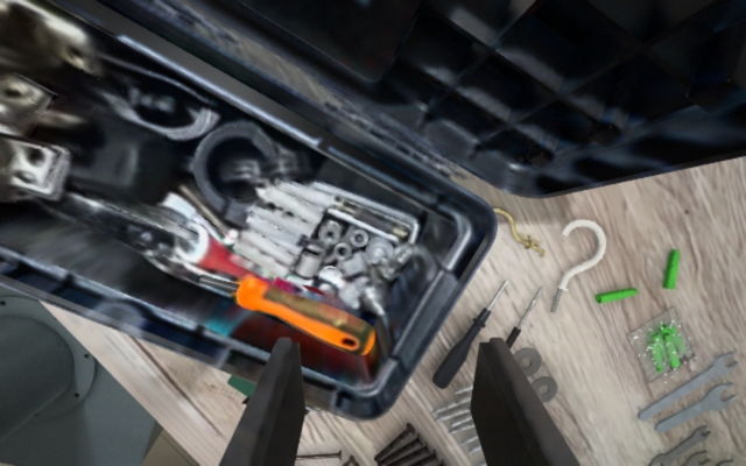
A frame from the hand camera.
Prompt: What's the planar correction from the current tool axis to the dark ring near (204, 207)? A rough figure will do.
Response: Left: 0.09 m / up: 0.03 m

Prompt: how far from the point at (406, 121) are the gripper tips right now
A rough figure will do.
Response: ~0.09 m

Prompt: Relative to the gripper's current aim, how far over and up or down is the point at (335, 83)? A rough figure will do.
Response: Left: 0.02 m / up: 0.09 m

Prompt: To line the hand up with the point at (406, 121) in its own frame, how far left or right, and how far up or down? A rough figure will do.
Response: Right: 0.01 m / up: 0.07 m

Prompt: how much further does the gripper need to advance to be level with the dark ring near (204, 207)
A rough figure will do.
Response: ~0.08 m

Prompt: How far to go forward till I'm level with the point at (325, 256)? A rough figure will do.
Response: ~0.09 m

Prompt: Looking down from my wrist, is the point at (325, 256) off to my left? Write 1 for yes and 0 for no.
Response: 1

